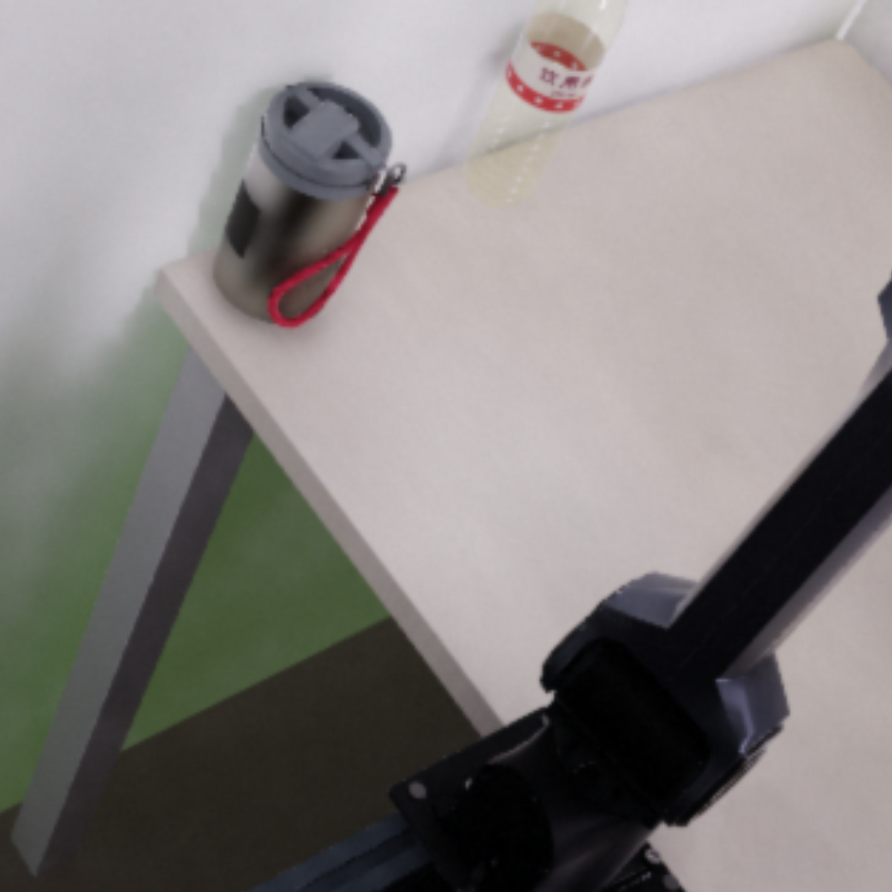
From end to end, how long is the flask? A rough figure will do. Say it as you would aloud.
fifteen centimetres
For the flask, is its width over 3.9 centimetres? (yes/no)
yes
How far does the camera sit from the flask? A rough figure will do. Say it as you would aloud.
one hundred seventeen centimetres
